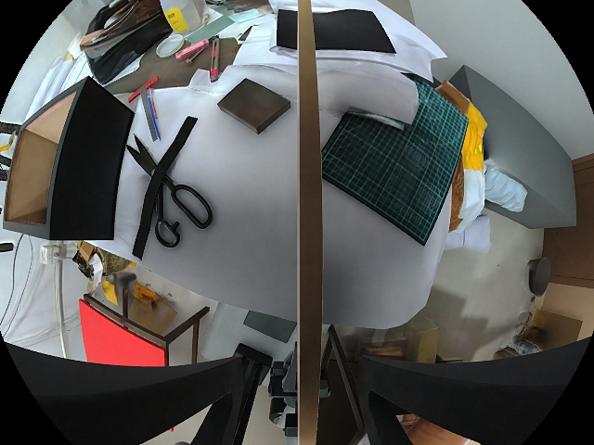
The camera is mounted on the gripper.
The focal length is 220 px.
- How far is the dark brown block at pixel (240, 100) from the tool's pointing line, up or down, in the wrist camera image? Round it. Use a full sentence.
- In the wrist camera image, the vertical offset of the dark brown block at pixel (240, 100) from the gripper's pointing line is 27 centimetres up.
- Relative to the gripper, how far over to the left or right is the black framed box at pixel (89, 149)? Round it. Use a full sentence.
- The left-right offset of the black framed box at pixel (89, 149) with respect to the end effector is 34 centimetres to the left.
- Estimate the straight-line distance from the gripper tips to the white paper at pixel (379, 91). Round it. Use a full sentence.
- From the end effector fingertips to the white paper at pixel (379, 91) it is 35 centimetres.
- Is the target, the black scissors at pixel (175, 188), left or right of where the fingers are? Use a full sentence.
- The side of the gripper that the black scissors at pixel (175, 188) is on is the left.
